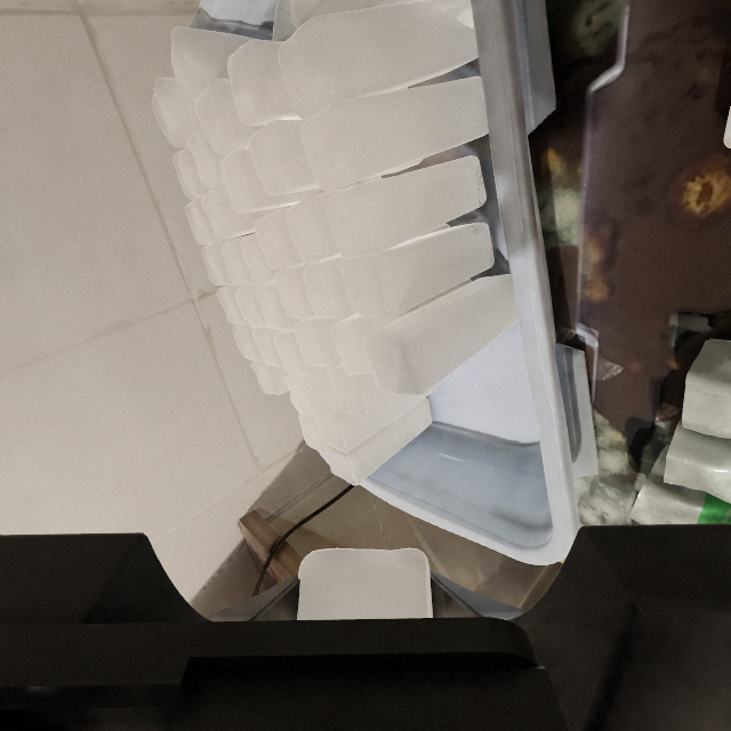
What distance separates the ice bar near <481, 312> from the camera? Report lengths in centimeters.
29.9 centimeters
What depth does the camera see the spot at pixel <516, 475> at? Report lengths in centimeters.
39.4 centimeters
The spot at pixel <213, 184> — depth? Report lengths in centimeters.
36.7 centimeters
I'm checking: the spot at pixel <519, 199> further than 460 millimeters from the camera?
no
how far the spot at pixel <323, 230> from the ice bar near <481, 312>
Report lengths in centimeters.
11.9 centimeters
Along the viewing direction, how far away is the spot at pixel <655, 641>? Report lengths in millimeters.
42 millimeters
